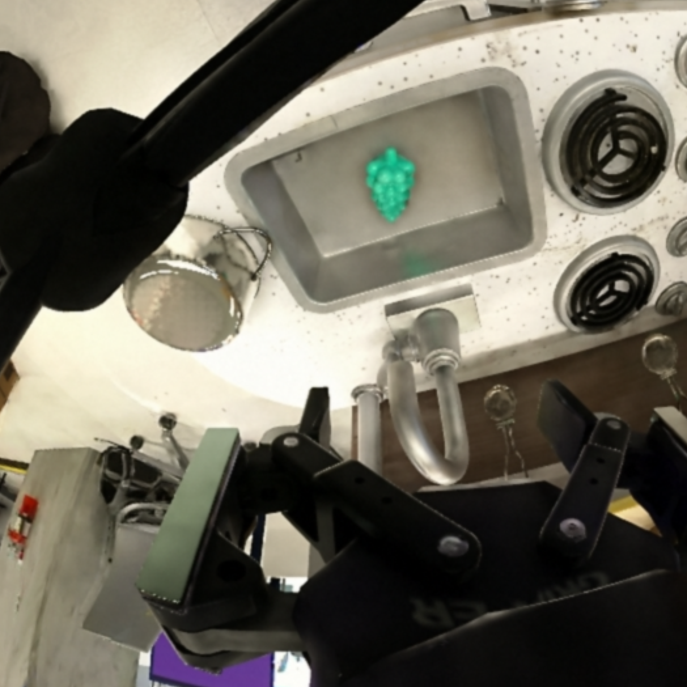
Give the depth of the hanging utensil at (496, 397) relative to the camera. Give it in millimetres. Format: JSON Answer: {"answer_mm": 411}
Tell me if the green toy at (385, 183) is beyond 200mm from the camera. Format: JSON Answer: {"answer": true}
the depth at the tap spout at (452, 408) (millimetres)? Format: JSON Answer: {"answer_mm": 329}
Depth estimate for the spot at (45, 350), please. Give it in millimetres. Format: JSON Answer: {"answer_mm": 1412}
Is the silver pot at (211, 309) in excess of 200mm from the lens? Format: JSON Answer: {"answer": true}
distance camera the spot at (367, 4)
Give it in millimetres. Format: JSON Answer: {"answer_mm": 18}
Depth check: is the spot at (660, 178) in front of the spot at (52, 13) from the camera's point of view? Format: JSON Answer: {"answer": true}
